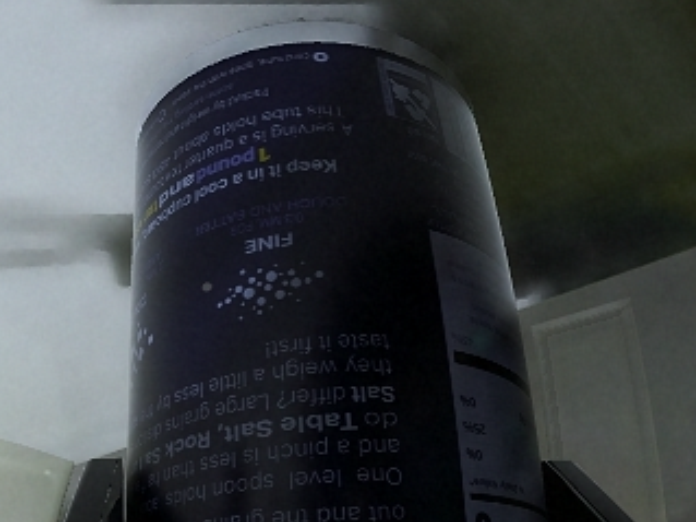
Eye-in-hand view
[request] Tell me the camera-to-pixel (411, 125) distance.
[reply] Looks like 157 mm.
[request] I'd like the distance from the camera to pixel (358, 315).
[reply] About 131 mm from the camera.
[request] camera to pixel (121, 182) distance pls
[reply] Roughly 219 mm from the viewpoint.
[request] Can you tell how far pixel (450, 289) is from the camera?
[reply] Looks like 140 mm.
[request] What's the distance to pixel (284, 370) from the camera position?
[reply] 126 mm from the camera.
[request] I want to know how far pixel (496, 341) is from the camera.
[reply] Looks like 143 mm.
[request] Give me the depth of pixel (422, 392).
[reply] Roughly 126 mm from the viewpoint.
